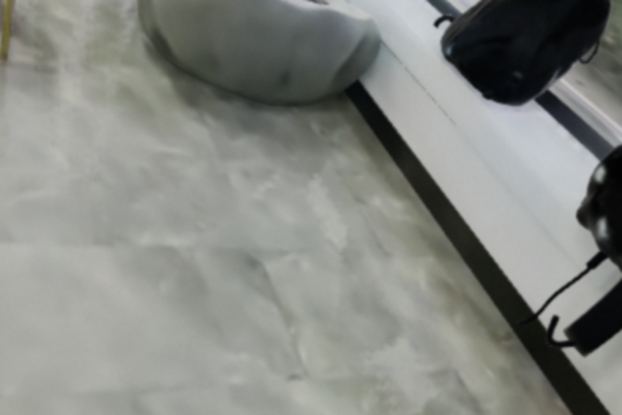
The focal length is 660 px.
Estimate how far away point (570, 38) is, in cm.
185.2
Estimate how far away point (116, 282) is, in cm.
150.2
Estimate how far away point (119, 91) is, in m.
2.166
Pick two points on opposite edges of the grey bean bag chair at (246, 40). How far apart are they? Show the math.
Real size: about 85.8 cm
Edges: (139, 21), (371, 64)
Size in the image = sqrt((371 - 139)^2 + (64 - 21)^2) = 236 px
